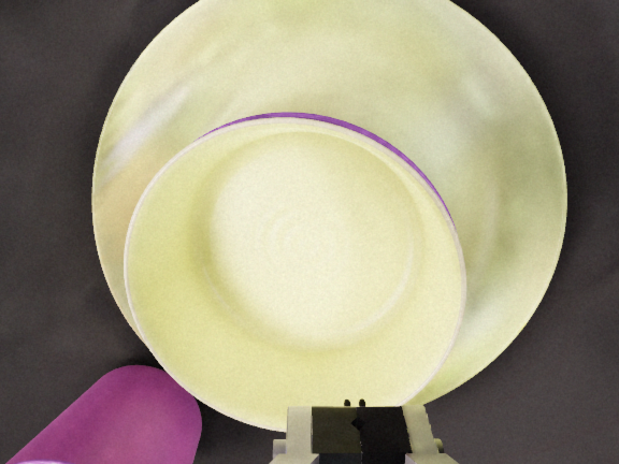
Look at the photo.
Q1. Determine whether point column 351, row 46 is positioned at a distance of less than 6.5 in from the camera. Write 1 for yes and 0 for no.
A1. 0

Q2. Estimate, in the real 3D scene, the distance from the yellow bowl @ column 273, row 302 to point column 593, row 8. In inches, please. Leave out the unit.
A2. 6.6

Q3. The yellow bowl @ column 273, row 302 is it farther from camera than point column 593, row 8? Write 1 for yes and 0 for no.
A3. 1

